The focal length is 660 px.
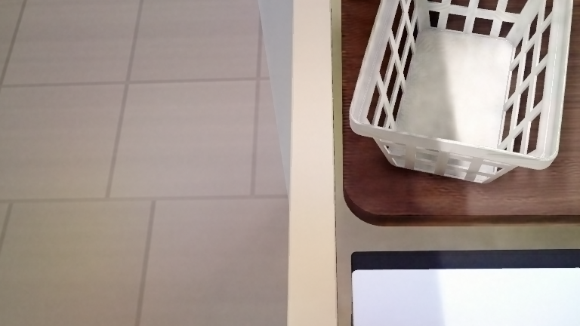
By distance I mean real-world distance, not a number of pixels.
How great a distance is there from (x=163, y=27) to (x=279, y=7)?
140.5cm

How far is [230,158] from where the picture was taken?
141.6 centimetres

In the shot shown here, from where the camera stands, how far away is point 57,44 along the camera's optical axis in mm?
1616

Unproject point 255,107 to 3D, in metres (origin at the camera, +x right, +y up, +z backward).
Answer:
(-0.076, 0.124, -1.480)

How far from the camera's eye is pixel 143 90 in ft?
5.003

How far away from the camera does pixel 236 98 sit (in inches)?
58.90

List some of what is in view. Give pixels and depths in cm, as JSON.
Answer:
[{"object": "white plastic basket", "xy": [457, 92], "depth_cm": 40.7}]

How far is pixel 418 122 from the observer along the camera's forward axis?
1.303 feet

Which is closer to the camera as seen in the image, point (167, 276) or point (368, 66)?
point (368, 66)

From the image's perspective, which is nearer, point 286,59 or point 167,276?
point 286,59

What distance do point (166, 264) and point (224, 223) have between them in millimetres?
139

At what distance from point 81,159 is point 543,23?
1.220 m

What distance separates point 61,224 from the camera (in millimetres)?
1363

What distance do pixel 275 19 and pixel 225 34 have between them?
1.347 meters

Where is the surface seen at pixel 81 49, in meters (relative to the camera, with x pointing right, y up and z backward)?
(-0.503, 0.274, -1.602)

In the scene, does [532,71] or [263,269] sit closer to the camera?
[532,71]

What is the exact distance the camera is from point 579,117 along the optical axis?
394 millimetres

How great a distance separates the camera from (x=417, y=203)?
1.221 feet
